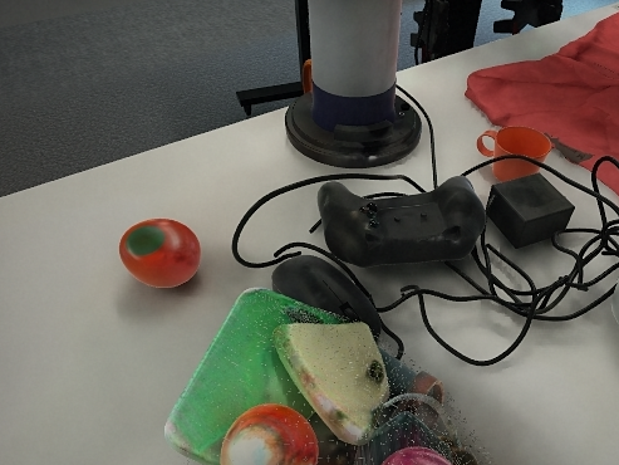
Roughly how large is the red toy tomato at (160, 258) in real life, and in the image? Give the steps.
Real size ≈ 5.7 cm
Edge pixels: (160, 218), (160, 287)
Size in pixels = 287 - 218 = 69 px
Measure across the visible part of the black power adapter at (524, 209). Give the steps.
Real size ≈ 6.5 cm
Edge pixels: (499, 231), (553, 186)
Size in pixels = √((553 - 499)² + (231 - 186)²) = 70 px
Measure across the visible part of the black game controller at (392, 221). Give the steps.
Real size ≈ 13.9 cm
Edge pixels: (322, 225), (485, 218)
Size in pixels = √((485 - 322)² + (225 - 218)²) = 163 px
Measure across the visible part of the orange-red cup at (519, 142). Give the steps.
Real size ≈ 7.7 cm
Edge pixels: (477, 138), (551, 146)
Size in pixels = √((551 - 477)² + (146 - 138)²) = 74 px
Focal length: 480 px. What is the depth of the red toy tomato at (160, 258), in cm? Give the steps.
Distance from the camera = focal length · real size / size in pixels = 480 · 5.7 / 69 = 39.7 cm
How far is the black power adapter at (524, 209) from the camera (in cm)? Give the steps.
Distance from the camera = focal length · real size / size in pixels = 480 · 6.5 / 70 = 44.6 cm
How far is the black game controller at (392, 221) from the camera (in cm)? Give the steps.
Distance from the camera = focal length · real size / size in pixels = 480 · 13.9 / 163 = 40.9 cm
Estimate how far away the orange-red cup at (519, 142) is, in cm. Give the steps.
Distance from the camera = focal length · real size / size in pixels = 480 · 7.7 / 74 = 49.9 cm
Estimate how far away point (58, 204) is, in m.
0.47
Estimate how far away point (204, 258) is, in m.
0.43
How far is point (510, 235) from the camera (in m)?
0.45
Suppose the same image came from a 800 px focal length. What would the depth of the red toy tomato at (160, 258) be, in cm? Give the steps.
Distance from the camera = focal length · real size / size in pixels = 800 · 5.7 / 69 = 66.1 cm
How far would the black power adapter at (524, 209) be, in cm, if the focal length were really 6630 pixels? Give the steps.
Distance from the camera = focal length · real size / size in pixels = 6630 · 6.5 / 70 = 615.6 cm
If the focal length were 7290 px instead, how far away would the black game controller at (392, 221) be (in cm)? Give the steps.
Distance from the camera = focal length · real size / size in pixels = 7290 · 13.9 / 163 = 621.7 cm
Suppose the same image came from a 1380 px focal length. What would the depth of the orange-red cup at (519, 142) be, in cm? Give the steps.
Distance from the camera = focal length · real size / size in pixels = 1380 · 7.7 / 74 = 143.6 cm
